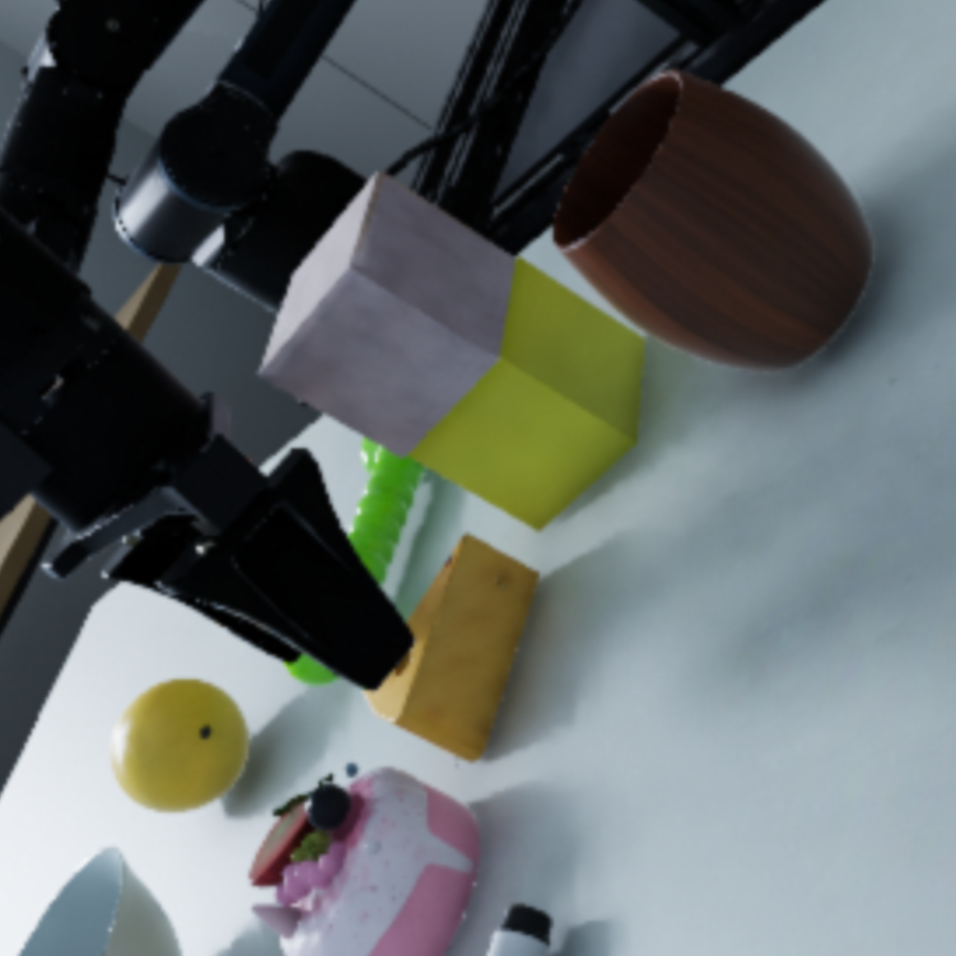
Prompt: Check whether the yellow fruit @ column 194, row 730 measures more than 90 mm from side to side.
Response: No.

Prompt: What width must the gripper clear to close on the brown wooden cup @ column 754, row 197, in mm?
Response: About 99 mm.

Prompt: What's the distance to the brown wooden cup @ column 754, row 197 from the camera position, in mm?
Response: About 451 mm.

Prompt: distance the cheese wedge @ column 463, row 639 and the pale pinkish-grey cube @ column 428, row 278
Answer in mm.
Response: About 122 mm.

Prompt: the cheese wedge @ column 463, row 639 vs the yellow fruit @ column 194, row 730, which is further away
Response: The yellow fruit.

